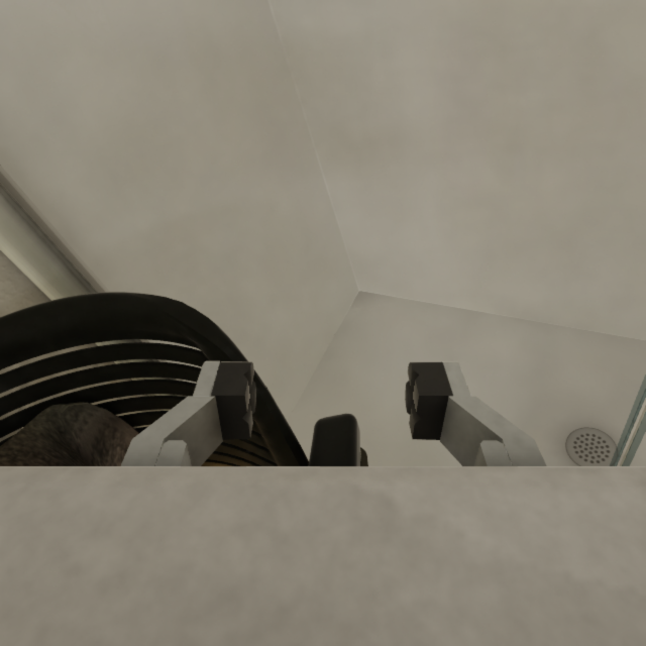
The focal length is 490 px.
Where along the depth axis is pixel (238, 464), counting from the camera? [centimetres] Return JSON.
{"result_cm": 61}

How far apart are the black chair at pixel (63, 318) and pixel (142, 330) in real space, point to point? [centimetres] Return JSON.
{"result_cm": 9}

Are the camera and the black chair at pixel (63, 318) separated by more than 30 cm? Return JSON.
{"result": true}

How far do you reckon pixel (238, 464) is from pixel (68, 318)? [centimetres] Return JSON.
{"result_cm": 26}

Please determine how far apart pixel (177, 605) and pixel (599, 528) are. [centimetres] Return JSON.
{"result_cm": 8}

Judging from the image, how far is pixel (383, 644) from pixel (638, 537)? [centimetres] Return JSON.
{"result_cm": 5}

